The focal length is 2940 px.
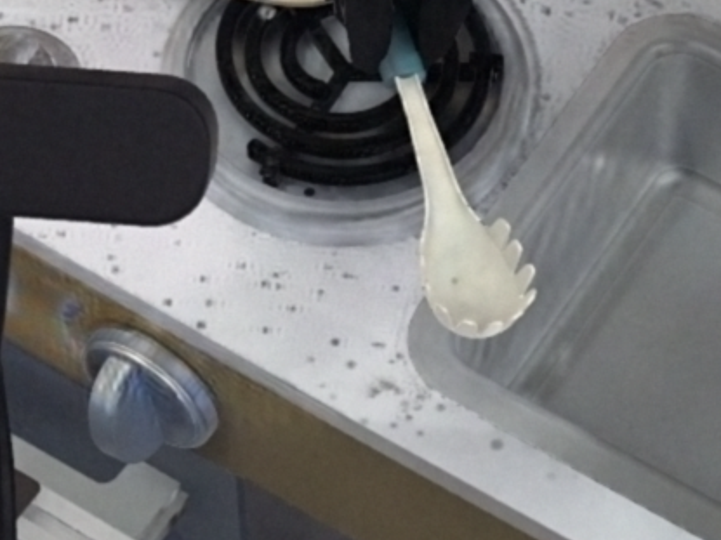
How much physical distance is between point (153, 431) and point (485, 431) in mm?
144

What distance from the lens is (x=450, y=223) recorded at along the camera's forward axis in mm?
940

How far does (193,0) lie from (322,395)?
165mm

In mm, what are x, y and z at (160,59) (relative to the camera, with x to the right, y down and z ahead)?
(-72, -76, 1064)

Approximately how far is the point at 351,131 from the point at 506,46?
67 mm

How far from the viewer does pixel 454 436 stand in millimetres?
979

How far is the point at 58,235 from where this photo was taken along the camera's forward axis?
1023 mm

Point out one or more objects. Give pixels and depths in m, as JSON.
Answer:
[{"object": "panel knob", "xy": [124, 393], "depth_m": 1.035}, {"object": "teal-handled utensil", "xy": [449, 242], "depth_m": 0.938}]

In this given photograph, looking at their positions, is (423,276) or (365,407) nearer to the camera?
(423,276)

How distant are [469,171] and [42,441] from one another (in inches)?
9.59

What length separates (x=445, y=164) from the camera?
3.099ft

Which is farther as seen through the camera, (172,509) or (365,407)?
(172,509)

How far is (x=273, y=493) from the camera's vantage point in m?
1.076

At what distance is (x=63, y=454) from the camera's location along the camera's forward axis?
1.166m

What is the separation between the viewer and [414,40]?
38.00 inches

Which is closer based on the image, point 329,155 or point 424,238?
point 424,238

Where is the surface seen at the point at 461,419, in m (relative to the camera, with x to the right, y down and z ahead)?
(0.034, 0.050, 0.983)

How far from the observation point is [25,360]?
43.97 inches
